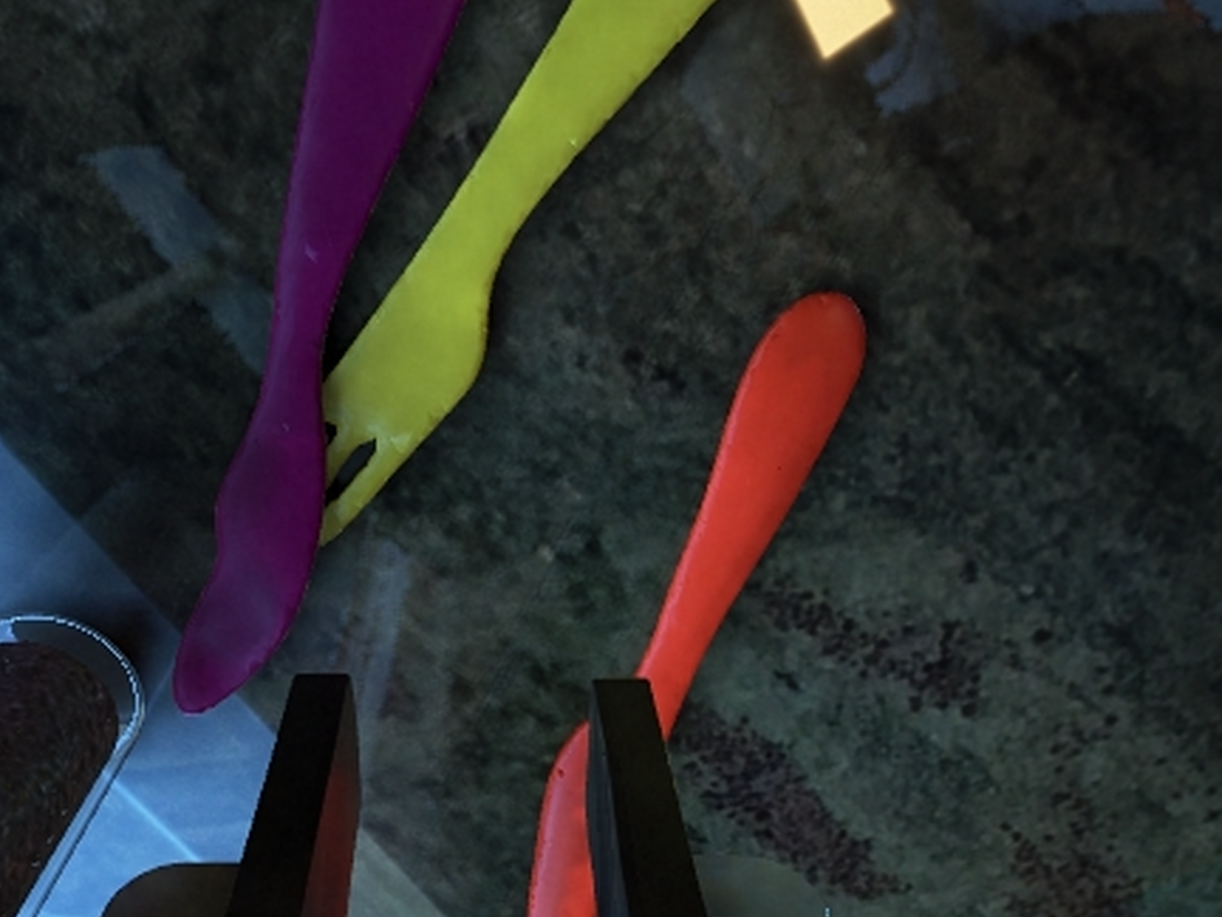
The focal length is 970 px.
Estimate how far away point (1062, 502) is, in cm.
19.8
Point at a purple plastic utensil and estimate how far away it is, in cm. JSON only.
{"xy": [380, 1], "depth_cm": 15.6}
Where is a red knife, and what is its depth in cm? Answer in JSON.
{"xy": [776, 380], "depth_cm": 18.3}
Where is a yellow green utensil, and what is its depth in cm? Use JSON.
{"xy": [405, 358], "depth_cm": 18.0}
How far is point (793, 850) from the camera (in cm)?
23.7
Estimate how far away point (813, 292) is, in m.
0.18
